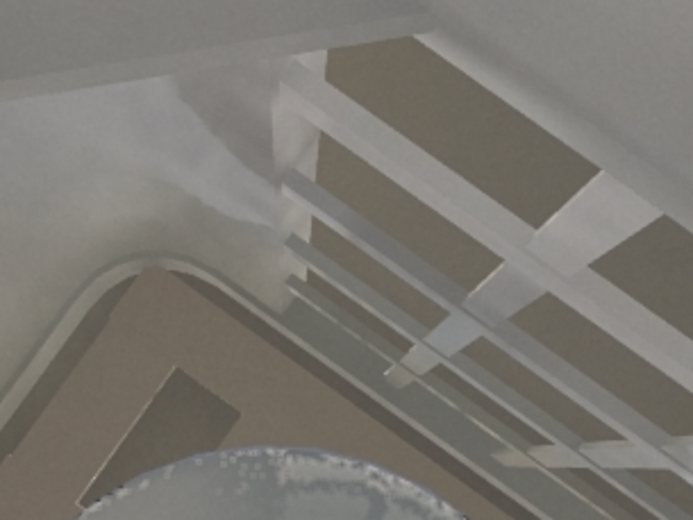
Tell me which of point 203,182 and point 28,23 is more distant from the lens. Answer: Point 203,182 is further away.
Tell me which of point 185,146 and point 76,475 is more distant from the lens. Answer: Point 76,475 is further away.
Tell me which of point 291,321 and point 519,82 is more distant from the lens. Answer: Point 291,321 is further away.
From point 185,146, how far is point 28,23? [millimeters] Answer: That's roughly 103 mm.
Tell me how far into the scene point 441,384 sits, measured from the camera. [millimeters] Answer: I'd say 231 mm.
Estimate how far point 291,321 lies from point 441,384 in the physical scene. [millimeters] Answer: I'd say 48 mm.
